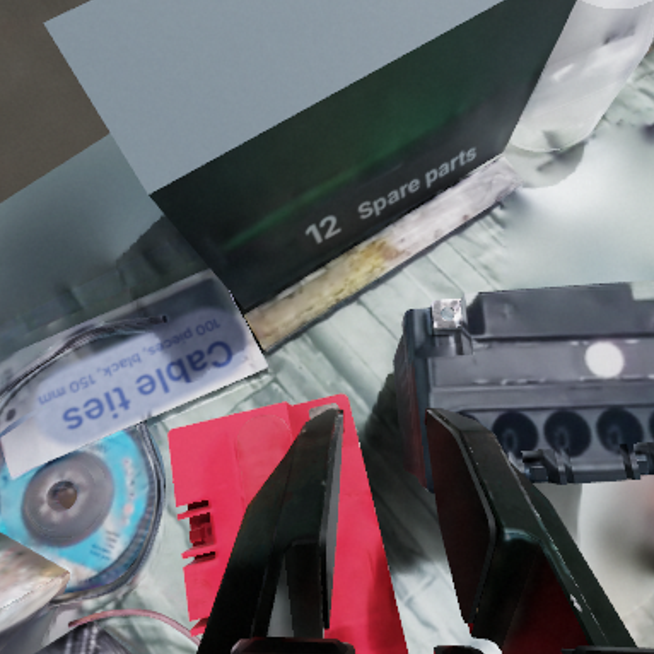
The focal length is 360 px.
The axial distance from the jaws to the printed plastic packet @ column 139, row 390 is 9.4 cm.
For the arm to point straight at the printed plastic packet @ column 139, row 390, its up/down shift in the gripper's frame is 4.9 cm down.
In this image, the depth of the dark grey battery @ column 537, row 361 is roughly 12.6 cm.
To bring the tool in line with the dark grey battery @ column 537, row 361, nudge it right.
